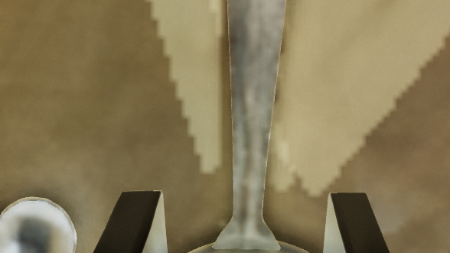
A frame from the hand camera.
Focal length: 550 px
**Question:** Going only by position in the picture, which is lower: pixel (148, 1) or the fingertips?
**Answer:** the fingertips

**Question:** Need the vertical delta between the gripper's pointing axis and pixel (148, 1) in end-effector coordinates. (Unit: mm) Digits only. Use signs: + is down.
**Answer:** -31

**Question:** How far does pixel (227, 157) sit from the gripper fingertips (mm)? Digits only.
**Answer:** 64

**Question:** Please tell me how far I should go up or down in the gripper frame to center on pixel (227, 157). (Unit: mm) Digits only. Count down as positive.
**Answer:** 13

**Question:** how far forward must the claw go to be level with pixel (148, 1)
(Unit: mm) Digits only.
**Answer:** 67

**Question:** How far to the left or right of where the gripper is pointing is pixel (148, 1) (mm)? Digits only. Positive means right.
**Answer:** -26

